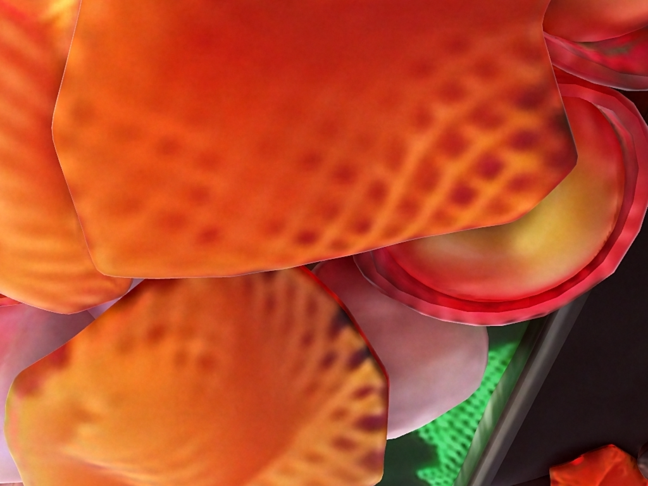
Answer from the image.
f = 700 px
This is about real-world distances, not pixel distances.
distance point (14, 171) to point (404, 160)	8 cm
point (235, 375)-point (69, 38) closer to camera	Point (69, 38)
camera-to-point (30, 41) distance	12 cm
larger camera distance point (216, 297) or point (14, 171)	Point (216, 297)
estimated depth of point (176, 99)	13 cm
